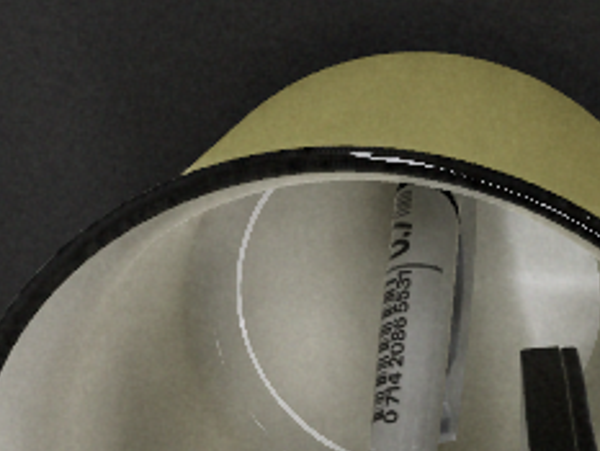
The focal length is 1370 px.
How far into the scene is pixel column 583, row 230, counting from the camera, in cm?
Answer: Roughly 13.7 cm.
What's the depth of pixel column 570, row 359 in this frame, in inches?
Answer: Its depth is about 6.4 in.
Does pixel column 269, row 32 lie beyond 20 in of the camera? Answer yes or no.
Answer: no
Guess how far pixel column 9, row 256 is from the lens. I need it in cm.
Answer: It's roughly 24.7 cm from the lens.
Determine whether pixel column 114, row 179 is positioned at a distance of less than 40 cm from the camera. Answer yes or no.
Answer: yes
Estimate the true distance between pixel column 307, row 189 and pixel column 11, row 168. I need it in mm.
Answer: 53 mm or so.
